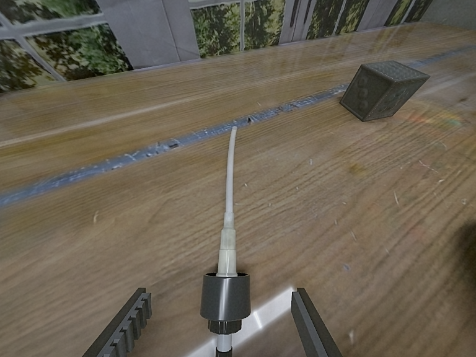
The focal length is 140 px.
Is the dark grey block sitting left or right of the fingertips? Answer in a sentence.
Measured against the claw, the dark grey block lies right.
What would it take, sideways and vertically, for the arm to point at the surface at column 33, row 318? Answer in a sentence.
In the plane perpendicular to the gripper's axis, the tool must move to align with the surface at column 33, row 318 by 0.126m left and 0.034m down.
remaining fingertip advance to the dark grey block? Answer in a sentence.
The approach-axis offset between the TCP and the dark grey block is 0.129m.
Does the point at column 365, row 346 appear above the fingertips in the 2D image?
No.
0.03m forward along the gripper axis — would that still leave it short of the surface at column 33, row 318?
No.
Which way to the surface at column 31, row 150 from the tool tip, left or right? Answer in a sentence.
Relative to my fingers, the surface at column 31, row 150 is on my left.
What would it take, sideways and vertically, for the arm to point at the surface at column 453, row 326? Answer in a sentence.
In the plane perpendicular to the gripper's axis, the tool must move to align with the surface at column 453, row 326 by 0.146m right and 0.037m down.
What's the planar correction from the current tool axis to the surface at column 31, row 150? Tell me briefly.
You'd move 0.249m left and 0.080m up.
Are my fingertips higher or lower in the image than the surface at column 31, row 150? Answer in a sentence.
The fingertips are lower in the image.
